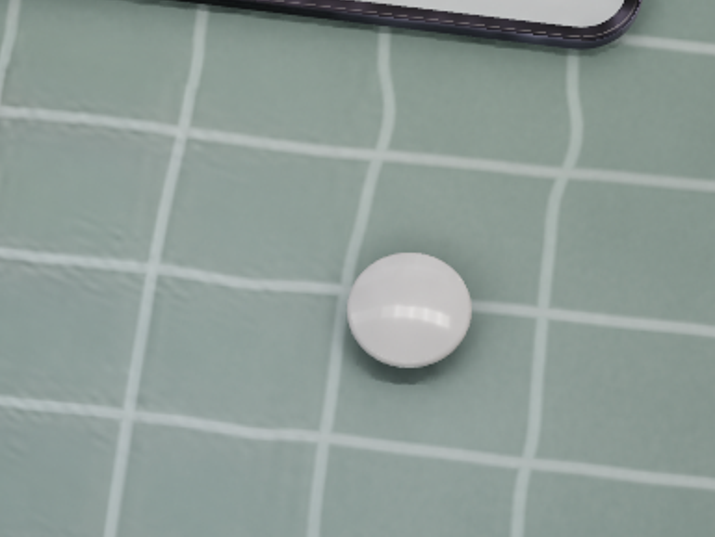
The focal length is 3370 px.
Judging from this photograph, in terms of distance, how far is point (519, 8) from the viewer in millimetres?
837

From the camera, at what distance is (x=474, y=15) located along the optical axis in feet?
2.744

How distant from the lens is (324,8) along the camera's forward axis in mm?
838

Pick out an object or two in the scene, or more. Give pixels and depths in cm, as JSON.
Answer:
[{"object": "small white disc", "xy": [403, 311], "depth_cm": 79.7}]

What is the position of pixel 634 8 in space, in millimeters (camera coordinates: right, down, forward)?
(69, -64, 836)

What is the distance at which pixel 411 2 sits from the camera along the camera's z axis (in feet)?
2.751

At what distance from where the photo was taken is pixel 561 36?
2.735ft

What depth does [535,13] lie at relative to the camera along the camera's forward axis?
837 mm

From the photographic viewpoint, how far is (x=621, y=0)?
32.98 inches

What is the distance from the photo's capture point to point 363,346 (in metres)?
0.798

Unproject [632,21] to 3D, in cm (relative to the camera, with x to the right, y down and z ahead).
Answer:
(6.8, -6.1, 83.7)
